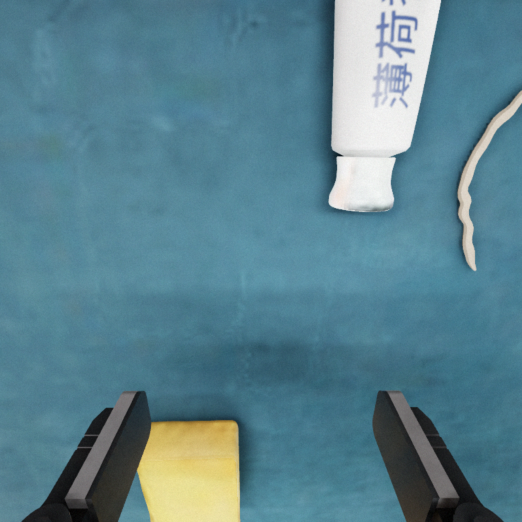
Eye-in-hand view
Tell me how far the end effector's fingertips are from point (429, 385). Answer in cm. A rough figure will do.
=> About 16 cm.
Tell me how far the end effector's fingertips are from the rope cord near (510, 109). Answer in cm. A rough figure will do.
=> About 17 cm.
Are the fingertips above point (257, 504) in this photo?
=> Yes.
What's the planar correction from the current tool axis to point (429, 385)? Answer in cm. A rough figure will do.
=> Right: 12 cm; down: 7 cm.
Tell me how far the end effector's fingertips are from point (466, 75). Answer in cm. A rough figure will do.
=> About 17 cm.
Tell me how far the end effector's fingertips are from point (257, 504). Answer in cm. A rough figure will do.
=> About 22 cm.
